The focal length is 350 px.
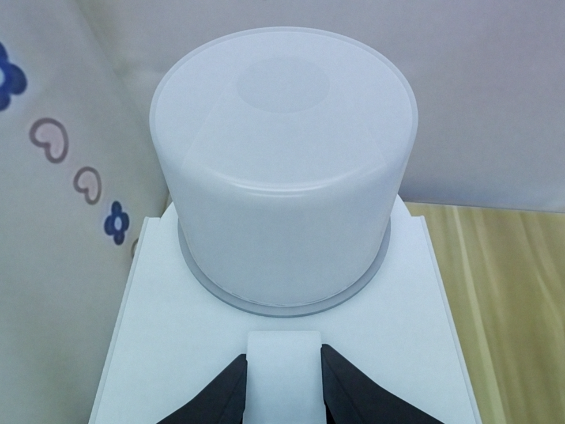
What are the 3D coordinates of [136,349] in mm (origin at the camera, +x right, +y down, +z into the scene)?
(-48, 45, 112)

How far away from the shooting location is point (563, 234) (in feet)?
1.129

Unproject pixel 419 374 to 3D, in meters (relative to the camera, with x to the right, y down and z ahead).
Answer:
(0.042, 0.051, 0.107)

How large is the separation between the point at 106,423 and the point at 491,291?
12.61 inches

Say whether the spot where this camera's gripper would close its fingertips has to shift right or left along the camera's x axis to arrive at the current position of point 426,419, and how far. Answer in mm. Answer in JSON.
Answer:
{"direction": "right", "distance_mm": 20}

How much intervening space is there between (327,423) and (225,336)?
0.147 ft

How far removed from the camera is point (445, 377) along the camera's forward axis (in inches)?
4.20

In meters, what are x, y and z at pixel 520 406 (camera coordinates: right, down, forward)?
(0.180, 0.147, 0.262)

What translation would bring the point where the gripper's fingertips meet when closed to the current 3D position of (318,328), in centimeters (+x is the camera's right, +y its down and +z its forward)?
(1.2, -0.5, 1.8)

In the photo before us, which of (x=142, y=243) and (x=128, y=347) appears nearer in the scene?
(x=128, y=347)

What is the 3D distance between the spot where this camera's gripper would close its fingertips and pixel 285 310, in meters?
0.022

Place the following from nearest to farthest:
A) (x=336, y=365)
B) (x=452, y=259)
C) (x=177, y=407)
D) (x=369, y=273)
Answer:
(x=336, y=365)
(x=177, y=407)
(x=369, y=273)
(x=452, y=259)

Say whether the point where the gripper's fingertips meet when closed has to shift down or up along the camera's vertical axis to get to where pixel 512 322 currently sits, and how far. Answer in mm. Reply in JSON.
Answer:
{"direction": "down", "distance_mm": 50}

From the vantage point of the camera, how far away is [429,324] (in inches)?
4.57

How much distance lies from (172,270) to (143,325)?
2.1cm

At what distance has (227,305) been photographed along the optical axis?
0.394 ft

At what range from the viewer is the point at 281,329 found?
0.379 feet

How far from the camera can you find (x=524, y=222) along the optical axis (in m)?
0.352

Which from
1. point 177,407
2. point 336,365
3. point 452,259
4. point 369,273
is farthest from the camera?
point 452,259

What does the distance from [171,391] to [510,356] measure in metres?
0.289

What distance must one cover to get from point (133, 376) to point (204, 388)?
0.052 metres

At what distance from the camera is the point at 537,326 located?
29.5cm

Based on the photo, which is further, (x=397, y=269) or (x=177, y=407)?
(x=397, y=269)

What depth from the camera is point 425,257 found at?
5.13 inches

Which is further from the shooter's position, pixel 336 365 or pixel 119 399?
pixel 119 399

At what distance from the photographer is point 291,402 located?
0.272ft
